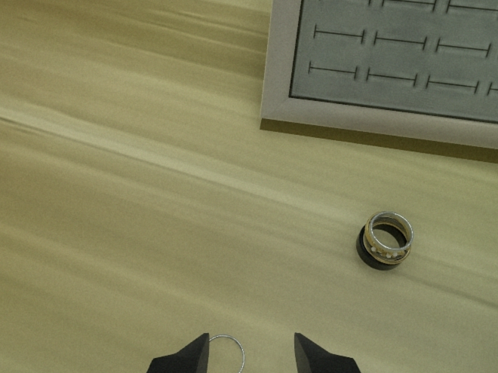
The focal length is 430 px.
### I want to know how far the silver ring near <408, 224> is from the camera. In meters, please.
0.195

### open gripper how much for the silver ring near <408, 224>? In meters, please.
0.019

